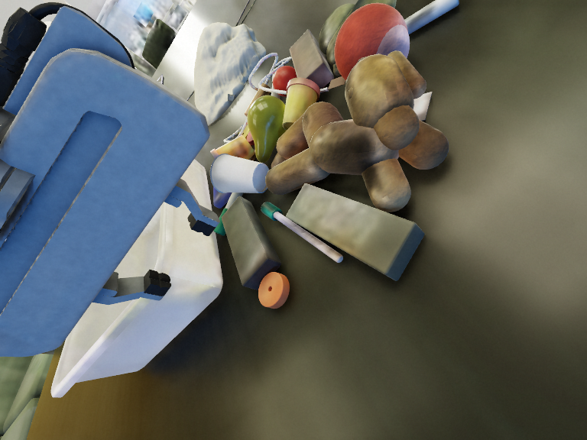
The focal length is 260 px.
Is the orange disc at pixel (274,286) at a shallower depth than the grey block at pixel (381,245)? Yes or no?
no

Work out how far the gray block at pixel (254,243) is from the camera's viewpoint. Use cm.
29.6

Depth of the white cloth at pixel (218,73) from the viewer (cm)?
57.7

